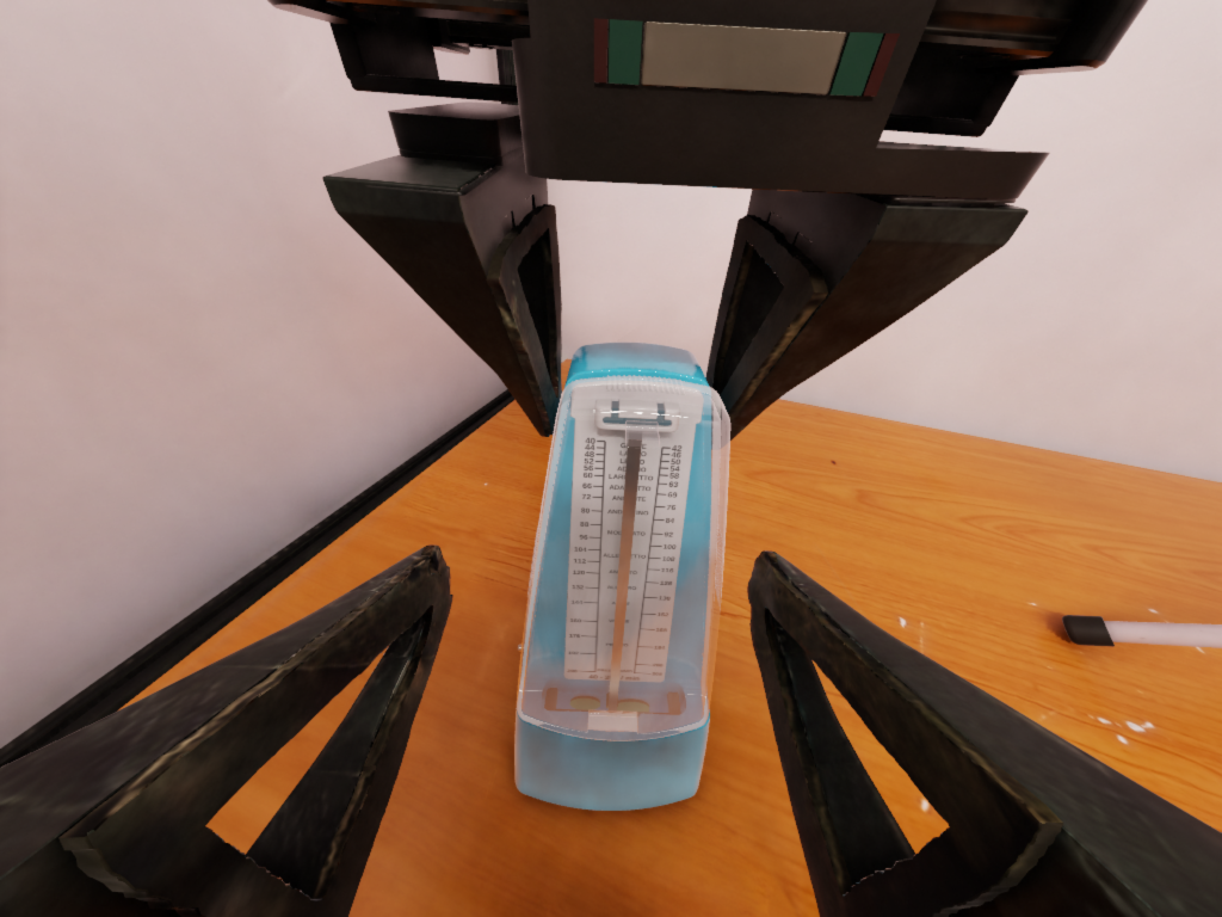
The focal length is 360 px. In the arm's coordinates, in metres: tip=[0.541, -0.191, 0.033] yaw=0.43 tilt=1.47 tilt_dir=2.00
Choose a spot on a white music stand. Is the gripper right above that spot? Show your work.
White music stand: pixel (1148, 632)
Where the gripper would land: (592, 728)
Error right in the image ≈ 0.343 m
Error up in the image ≈ 0.057 m
Image right, in the arm's axes = (cos(yaw), sin(yaw)) = (cos(0.43), sin(0.43)) = (0.909, 0.417)
Image up, in the arm's axes = (-sin(yaw), cos(yaw)) = (-0.417, 0.909)
Move = error right × image right + error up × image up = 0.343 × (0.909, 0.417) + 0.057 × (-0.417, 0.909) = (0.288, 0.195) m
New position = tip + move = (0.541, -0.191) + (0.288, 0.195) = (0.829, 0.004) m
Distance to move = √(0.288² + 0.195²) = 0.348 m
Lined up (within 0.02 m)? 0.348 ≥ 0.02, so no
